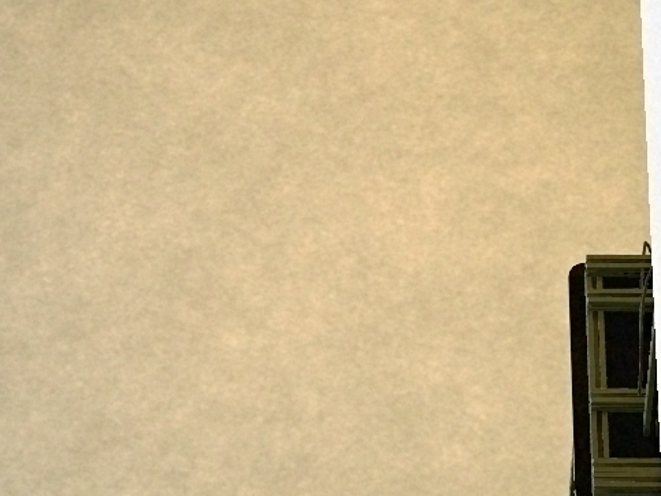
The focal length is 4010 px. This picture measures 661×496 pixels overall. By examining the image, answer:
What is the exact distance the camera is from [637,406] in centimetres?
466.3

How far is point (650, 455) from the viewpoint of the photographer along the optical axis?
4650mm

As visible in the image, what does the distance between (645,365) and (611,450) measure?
13.2 centimetres

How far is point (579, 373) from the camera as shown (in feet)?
15.50

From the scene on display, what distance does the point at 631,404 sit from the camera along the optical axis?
465.3 centimetres

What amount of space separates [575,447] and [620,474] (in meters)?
0.09

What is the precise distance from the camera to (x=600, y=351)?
472.1cm

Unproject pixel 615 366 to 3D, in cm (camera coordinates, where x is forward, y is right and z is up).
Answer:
(473.2, 33.6, -14.0)

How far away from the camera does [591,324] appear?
186.86 inches

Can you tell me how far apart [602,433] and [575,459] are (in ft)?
0.14

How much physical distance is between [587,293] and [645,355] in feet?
0.33

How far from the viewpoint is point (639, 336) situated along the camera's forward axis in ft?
14.93

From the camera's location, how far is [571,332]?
15.630ft

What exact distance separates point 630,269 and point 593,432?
23.5cm

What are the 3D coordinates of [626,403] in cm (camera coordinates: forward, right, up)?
(465.1, 34.3, -18.0)

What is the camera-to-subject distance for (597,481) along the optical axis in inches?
180.22

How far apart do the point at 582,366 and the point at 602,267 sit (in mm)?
127

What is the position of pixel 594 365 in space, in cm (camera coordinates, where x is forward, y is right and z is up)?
(470.8, 31.0, -13.8)
